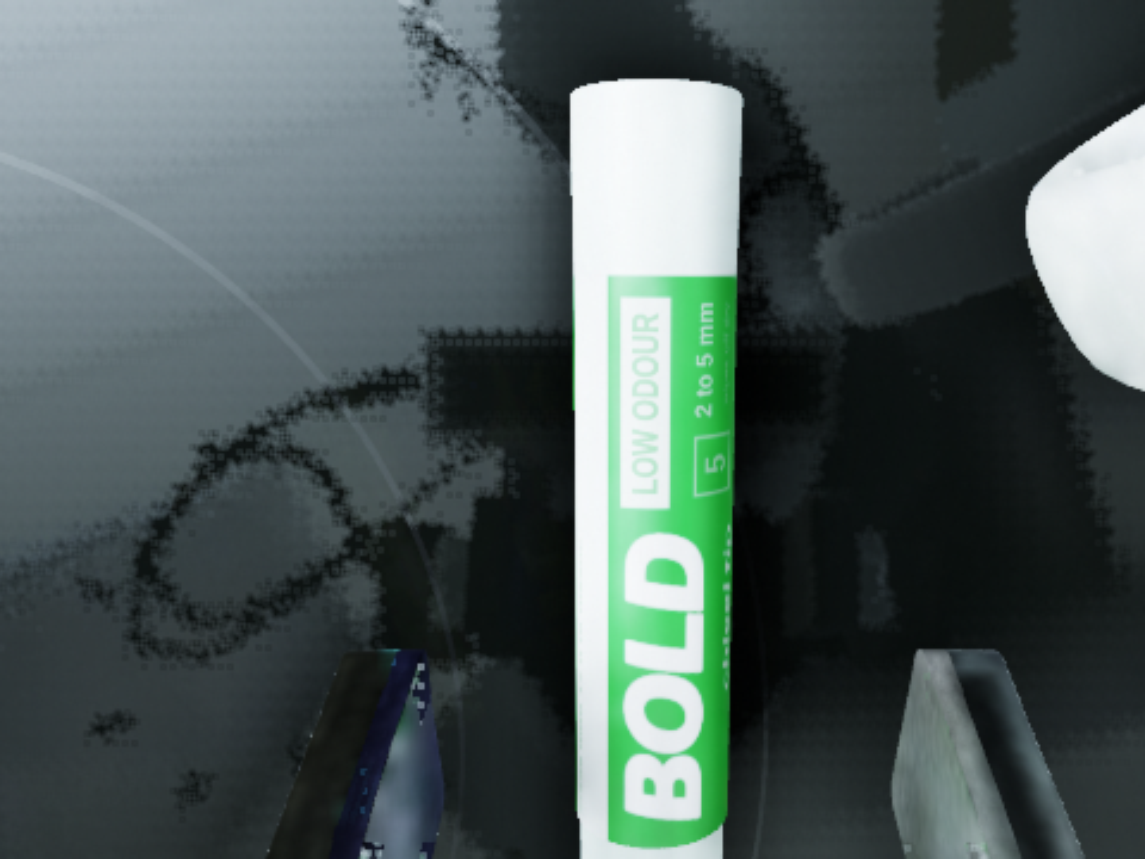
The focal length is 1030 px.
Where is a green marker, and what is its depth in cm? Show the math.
Pixel: (676, 242)
Edges: (574, 468), (731, 468)
Apparent size = 731 - 574 = 157 px
Real size ~ 1.7 cm
Distance = focal length * real size / apparent size = 1030 * 1.7 / 157 = 11.2 cm
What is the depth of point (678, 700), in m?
0.112
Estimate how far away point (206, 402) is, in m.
0.125
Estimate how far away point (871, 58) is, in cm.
11.9
